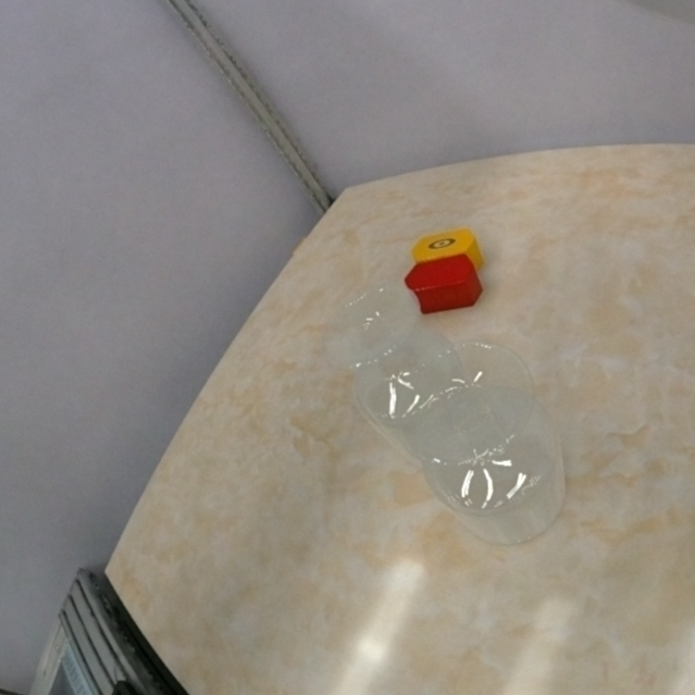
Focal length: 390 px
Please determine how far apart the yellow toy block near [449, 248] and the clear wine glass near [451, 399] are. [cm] 22.8
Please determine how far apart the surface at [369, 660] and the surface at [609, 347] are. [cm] 26.2
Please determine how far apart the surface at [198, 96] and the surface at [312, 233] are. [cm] 30.3
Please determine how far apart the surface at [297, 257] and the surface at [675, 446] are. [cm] 51.8
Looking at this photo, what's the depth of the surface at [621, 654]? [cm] 11.3
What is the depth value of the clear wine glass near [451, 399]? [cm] 14.1
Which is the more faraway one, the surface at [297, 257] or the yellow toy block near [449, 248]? surface at [297, 257]
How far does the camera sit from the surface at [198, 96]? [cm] 49.4
